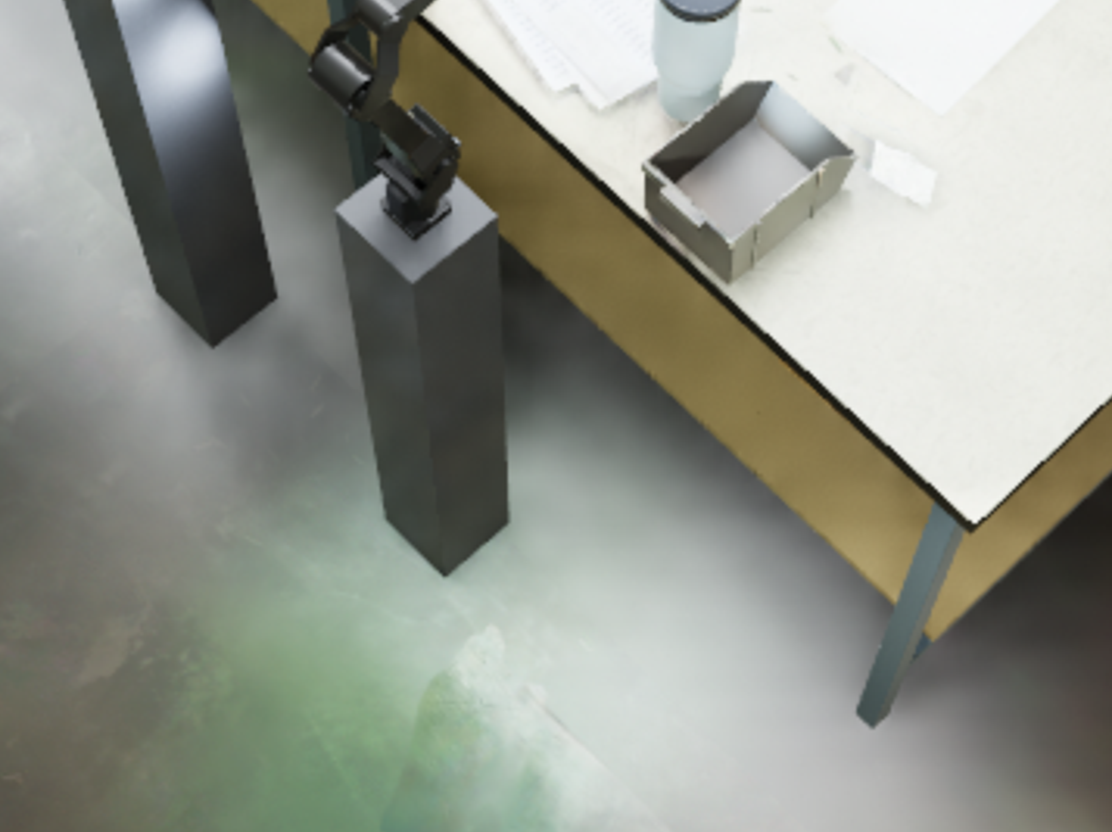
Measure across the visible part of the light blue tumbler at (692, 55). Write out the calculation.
Physical span ≈ 9.7 cm
Endpoints: (651, 51), (731, 60)
Span in the image = sqrt((731 - 651)^2 + (60 - 51)^2) = 81 px
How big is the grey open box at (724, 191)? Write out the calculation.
Physical span ≈ 23.5 cm
Endpoints: (677, 239), (806, 110)
Span in the image = sqrt((806 - 677)^2 + (239 - 110)^2) = 182 px
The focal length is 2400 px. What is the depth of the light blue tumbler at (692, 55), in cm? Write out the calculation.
Depth = focal length * physical span / span in the image = 2400 * 9.7 / 81 = 287.4 cm
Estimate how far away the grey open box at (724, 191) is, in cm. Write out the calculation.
Depth = focal length * physical span / span in the image = 2400 * 23.5 / 182 = 309.9 cm
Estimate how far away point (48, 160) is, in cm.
404.0
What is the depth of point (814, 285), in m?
2.954
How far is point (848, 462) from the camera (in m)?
3.671
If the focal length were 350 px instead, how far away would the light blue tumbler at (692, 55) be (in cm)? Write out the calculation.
Depth = focal length * physical span / span in the image = 350 * 9.7 / 81 = 41.9 cm
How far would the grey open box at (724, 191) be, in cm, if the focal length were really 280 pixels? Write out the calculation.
Depth = focal length * physical span / span in the image = 280 * 23.5 / 182 = 36.2 cm
